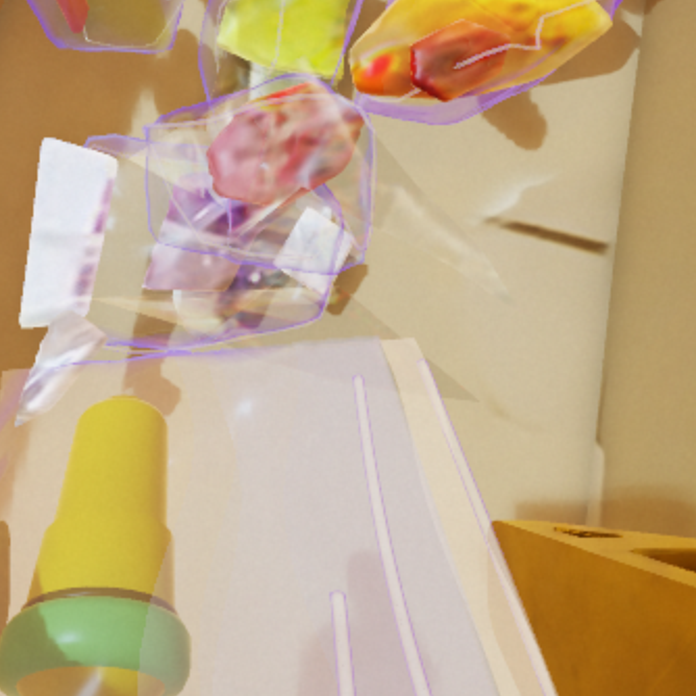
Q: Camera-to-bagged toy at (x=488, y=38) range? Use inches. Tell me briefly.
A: Roughly 7.1 inches.
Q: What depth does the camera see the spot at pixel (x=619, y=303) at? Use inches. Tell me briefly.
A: Depth: 10.3 inches.
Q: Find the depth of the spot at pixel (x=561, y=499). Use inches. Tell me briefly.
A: Roughly 10.4 inches from the viewpoint.
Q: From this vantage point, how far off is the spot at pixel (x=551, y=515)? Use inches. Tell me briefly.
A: Approximately 10.4 inches.
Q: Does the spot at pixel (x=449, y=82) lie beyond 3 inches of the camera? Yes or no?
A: yes
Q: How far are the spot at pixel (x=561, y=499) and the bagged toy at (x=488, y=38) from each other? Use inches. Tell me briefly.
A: Straight line: 6.7 inches.
